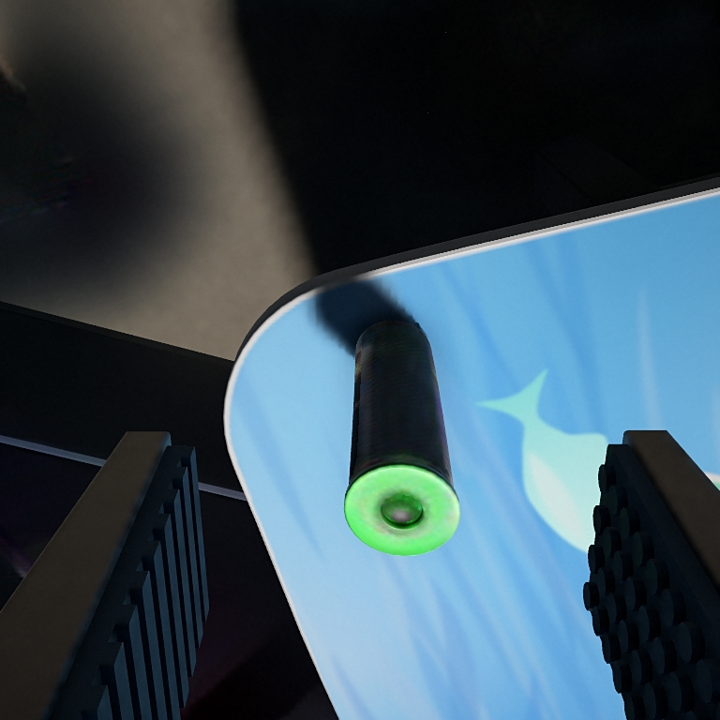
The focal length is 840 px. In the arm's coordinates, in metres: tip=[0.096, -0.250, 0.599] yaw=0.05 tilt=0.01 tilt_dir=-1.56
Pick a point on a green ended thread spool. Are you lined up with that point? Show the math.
Green ended thread spool: pixel (397, 498)
Spot straight below the gripper: (365, 60)
Offset right in the image ~ 0.003 m
Offset up in the image ~ -0.026 m
Image right, in the arm's axes = (cos(yaw), sin(yaw)) = (cos(0.05), sin(0.05)) = (0.999, 0.050)
Image up, in the arm's axes = (-sin(yaw), cos(yaw)) = (-0.050, 0.999)
Move = offset right * image right + offset up * image up = 0.003 * (0.999, 0.050) + (-0.026) * (-0.050, 0.999) = (0.004, -0.026) m
Target = tip + move = (0.096, -0.250) + (0.004, -0.026) = (0.100, -0.276) m
Length of the move = sqrt(0.004**2 + (-0.026)**2) = 0.026 m
Lined up (within 0.02 m)? 0.026 >= 0.02, so no
